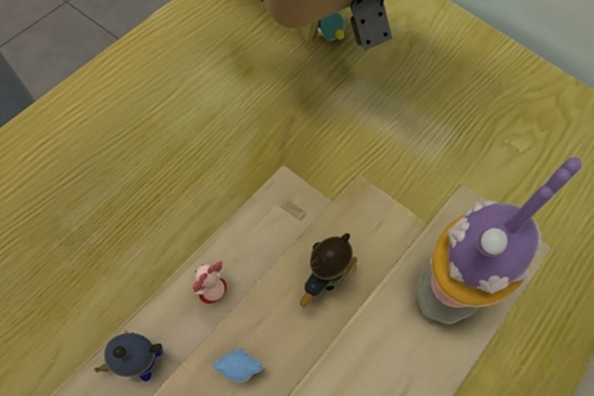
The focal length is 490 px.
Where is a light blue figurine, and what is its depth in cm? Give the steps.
Location: (242, 363)
Edges: (225, 355), (250, 376)
Span in pixels = sqrt((250 - 225)^2 + (376 - 355)^2) = 33 px
True span: about 1.8 cm
Distance from the camera = focal length * true span / span in pixels = 490 * 1.8 / 33 = 26.7 cm
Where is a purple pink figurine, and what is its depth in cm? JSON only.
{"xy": [474, 252], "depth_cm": 17.8}
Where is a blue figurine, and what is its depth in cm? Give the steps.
Location: (131, 357)
Edges: (121, 376), (140, 335)
Span in pixels = sqrt((140 - 121)^2 + (376 - 335)^2) = 45 px
True span: about 2.7 cm
Distance from the camera = focal length * true span / span in pixels = 490 * 2.7 / 45 = 29.4 cm
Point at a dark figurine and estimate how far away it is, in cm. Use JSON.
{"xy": [325, 254], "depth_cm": 25.6}
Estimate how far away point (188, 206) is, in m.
0.432
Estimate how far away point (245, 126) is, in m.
0.468
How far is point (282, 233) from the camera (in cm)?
37.9
